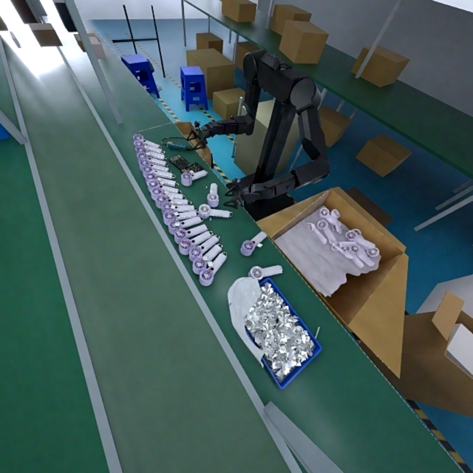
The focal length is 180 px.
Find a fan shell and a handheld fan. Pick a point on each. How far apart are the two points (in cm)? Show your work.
Fan shell: at (206, 213), depth: about 100.4 cm
Handheld fan: at (206, 274), depth: about 84.0 cm
Gap in the image plane: about 30.4 cm
Depth gap = 100.4 - 84.0 = 16.4 cm
Total distance = sqrt(gap in the image plane^2 + depth gap^2) = sqrt(30.4^2 + 16.4^2) = 34.5 cm
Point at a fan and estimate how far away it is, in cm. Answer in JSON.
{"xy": [185, 177], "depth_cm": 112.5}
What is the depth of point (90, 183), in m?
1.085
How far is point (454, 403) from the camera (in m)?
1.053
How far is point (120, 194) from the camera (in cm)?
107.0
